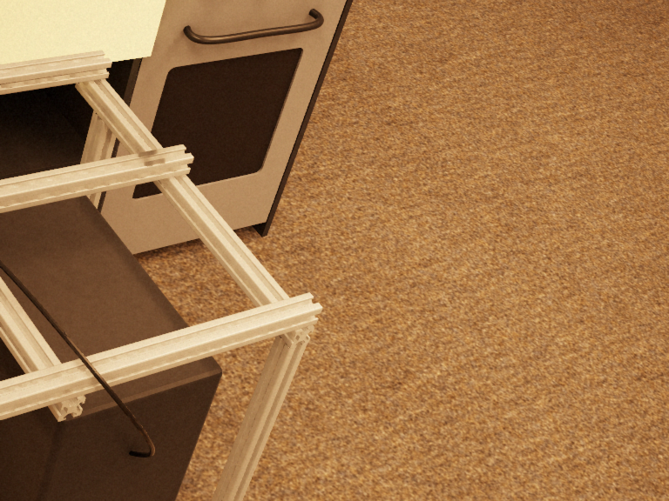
Which would the camera see as farther away: point (413,30) or point (273,32)? Answer: Point (413,30)
Could you estimate how far point (410,421) is from the camera? Answer: 1.91 m
Point (408,351) is less than 1 m from camera, true? Return a boolean. Answer: False
